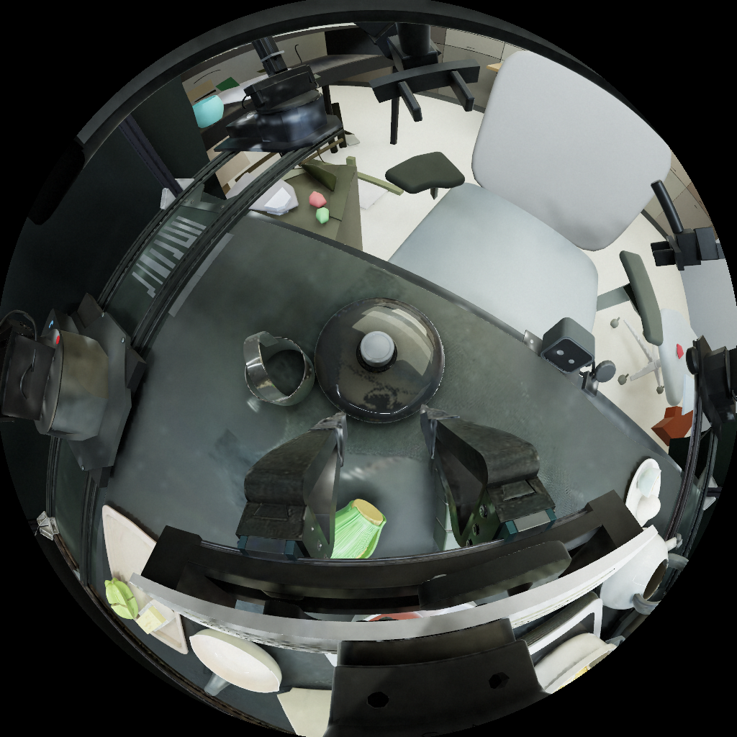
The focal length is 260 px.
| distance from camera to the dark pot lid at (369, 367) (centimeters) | 20.8 |
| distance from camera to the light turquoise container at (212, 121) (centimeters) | 39.1 |
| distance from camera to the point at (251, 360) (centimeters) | 15.4 |
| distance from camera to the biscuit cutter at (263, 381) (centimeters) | 15.9 |
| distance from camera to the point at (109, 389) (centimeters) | 19.2 |
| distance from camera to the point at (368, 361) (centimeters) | 19.7 |
